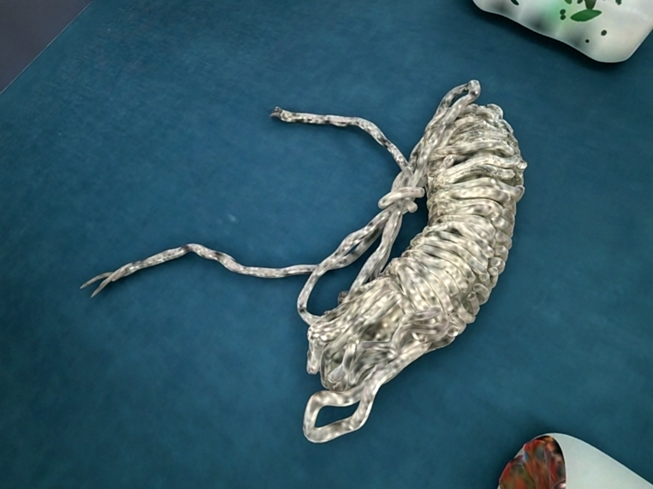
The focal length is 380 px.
Q: What's the depth of the surface at (636, 425) in this frame, in cm? Return JSON.
A: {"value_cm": 15.7}
Q: Based on this photo, what's the distance between the coiled rope near (352, 356) and the surface at (172, 174), in cm? Return JSON.
A: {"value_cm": 16.7}
Q: Let me know the depth of the coiled rope near (352, 356). Measure in cm. Return JSON.
A: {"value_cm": 14.2}
Q: Work out how far the surface at (522, 306) is from the camera's viewpoint. Measure in cm. Return JSON.
A: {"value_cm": 18.0}
Q: Which object has the greater depth, the surface at (487, 386) or the surface at (330, 160)? Return JSON.
A: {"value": "surface at (330, 160)"}
Q: From where the camera sits, does the surface at (90, 244) lie nearer than the surface at (245, 407)? Return JSON.
A: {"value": false}
Q: Checking: how far is the surface at (172, 174) from my camera right now, in cm? Return JSON.
A: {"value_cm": 23.7}
